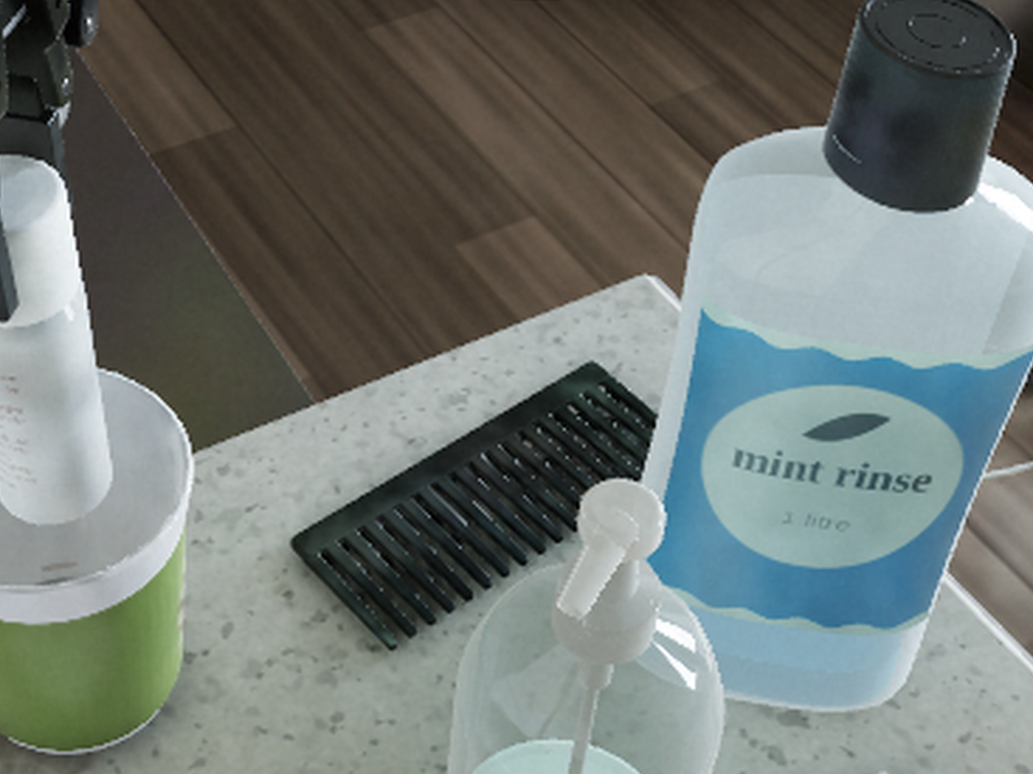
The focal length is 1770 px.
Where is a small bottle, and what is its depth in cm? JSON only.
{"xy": [43, 432], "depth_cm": 50.2}
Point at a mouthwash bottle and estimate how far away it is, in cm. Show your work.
Pixel: (812, 311)
Edge pixels: (664, 388), (990, 454)
Apparent size = sqrt((990 - 664)^2 + (454 - 388)^2) = 333 px
Real size: about 9.6 cm
Distance = focal length * real size / apparent size = 1770 * 9.6 / 333 = 51.0 cm
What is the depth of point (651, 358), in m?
0.733
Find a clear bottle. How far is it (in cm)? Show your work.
Pixel: (617, 665)
Edge pixels: (453, 703), (722, 731)
Apparent size = sqrt((722 - 453)^2 + (731 - 703)^2) = 270 px
Real size: about 7.5 cm
Distance = focal length * real size / apparent size = 1770 * 7.5 / 270 = 49.2 cm
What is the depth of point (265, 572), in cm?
64.9
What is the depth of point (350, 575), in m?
0.645
